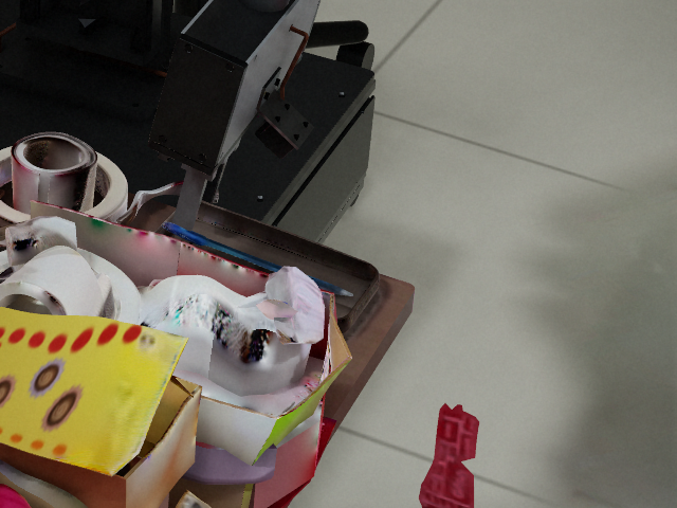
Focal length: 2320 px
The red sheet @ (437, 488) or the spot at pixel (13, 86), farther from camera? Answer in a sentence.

That's the spot at pixel (13, 86).

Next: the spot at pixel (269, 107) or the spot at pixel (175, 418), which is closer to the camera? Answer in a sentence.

It's the spot at pixel (175, 418).

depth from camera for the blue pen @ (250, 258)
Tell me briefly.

Looks like 5.0 feet.

